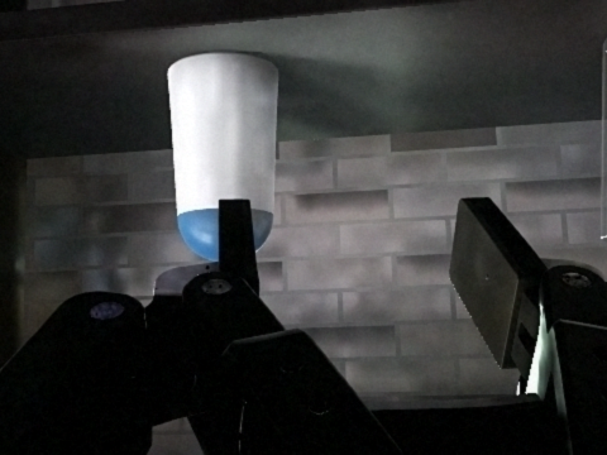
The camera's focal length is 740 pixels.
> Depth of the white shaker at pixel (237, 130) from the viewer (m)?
0.215 meters
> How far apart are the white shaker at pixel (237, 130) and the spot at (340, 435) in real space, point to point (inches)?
5.6 inches
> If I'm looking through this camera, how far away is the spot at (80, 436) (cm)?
10.1 centimeters
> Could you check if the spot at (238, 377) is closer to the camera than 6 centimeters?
No
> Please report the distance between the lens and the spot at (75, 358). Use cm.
10.3 centimeters
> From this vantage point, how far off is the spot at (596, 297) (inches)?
4.9 inches
